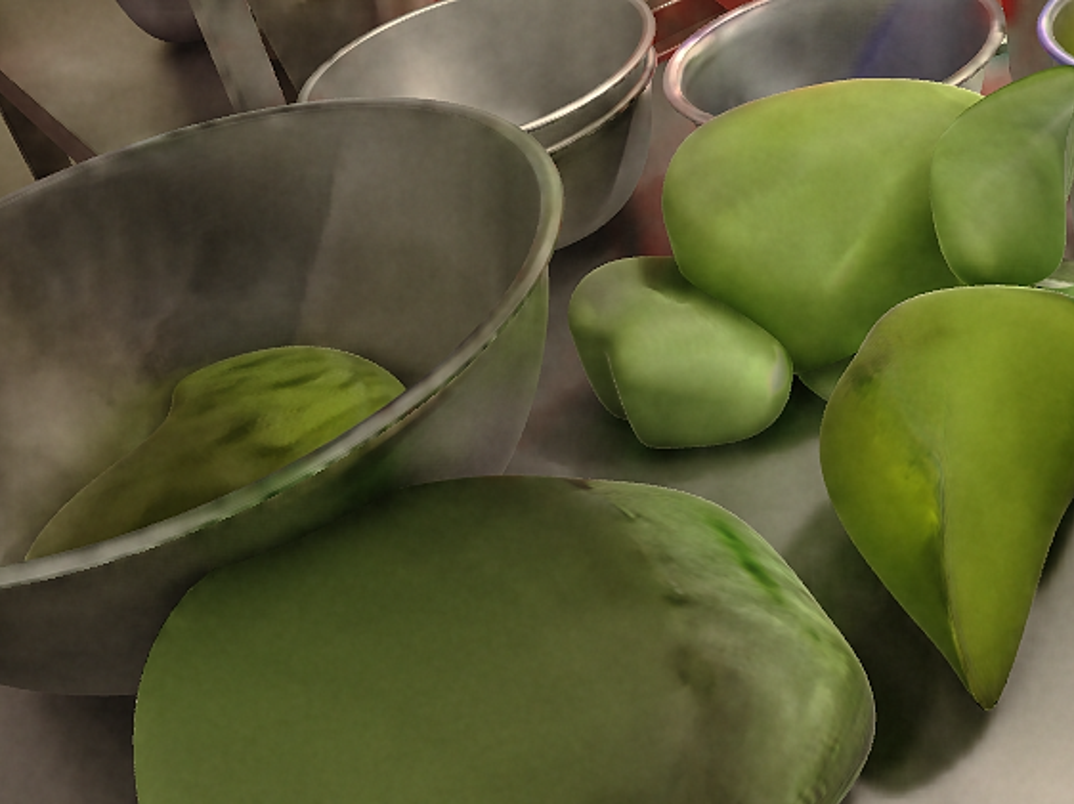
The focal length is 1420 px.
The green chayote near (954, 445) has a width of 7.9 cm.
Looking through the camera, the green chayote near (954, 445) is about 40.5 cm away.
